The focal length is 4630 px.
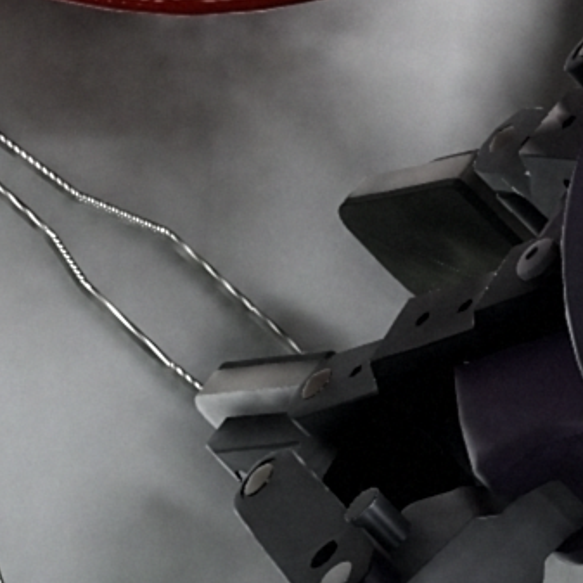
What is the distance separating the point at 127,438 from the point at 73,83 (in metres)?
0.054

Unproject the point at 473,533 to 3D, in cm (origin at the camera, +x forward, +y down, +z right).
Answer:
(57.5, 3.0, 2.3)

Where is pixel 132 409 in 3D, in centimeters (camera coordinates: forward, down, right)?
(69.2, 1.8, -2.4)

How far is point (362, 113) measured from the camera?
0.714m

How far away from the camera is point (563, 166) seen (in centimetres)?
61.8

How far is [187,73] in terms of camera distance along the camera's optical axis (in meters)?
0.706

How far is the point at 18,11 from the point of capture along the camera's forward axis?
69.8 centimetres

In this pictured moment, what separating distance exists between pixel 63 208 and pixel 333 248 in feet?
0.142

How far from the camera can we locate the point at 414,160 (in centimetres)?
71.6

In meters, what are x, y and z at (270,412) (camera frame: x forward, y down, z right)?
(0.657, 0.017, -0.003)

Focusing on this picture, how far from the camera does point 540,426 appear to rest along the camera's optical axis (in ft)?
1.862

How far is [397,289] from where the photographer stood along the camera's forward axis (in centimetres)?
71.0

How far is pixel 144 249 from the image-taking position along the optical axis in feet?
2.288

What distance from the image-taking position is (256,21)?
71.1 cm
